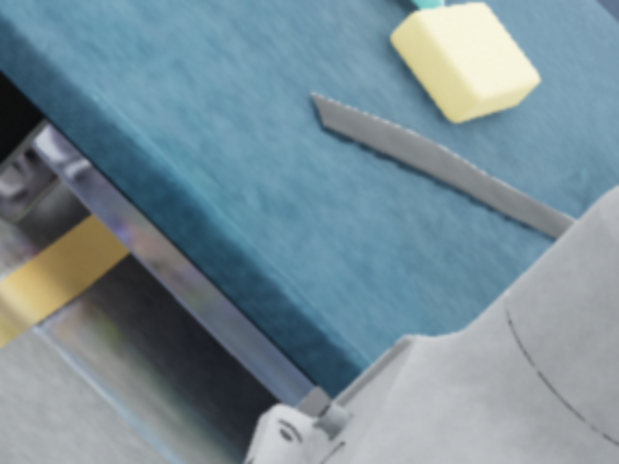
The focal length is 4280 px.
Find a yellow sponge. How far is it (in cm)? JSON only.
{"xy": [432, 44], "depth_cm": 256.4}
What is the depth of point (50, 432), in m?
3.632
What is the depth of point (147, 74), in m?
2.299
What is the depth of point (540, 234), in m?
2.546
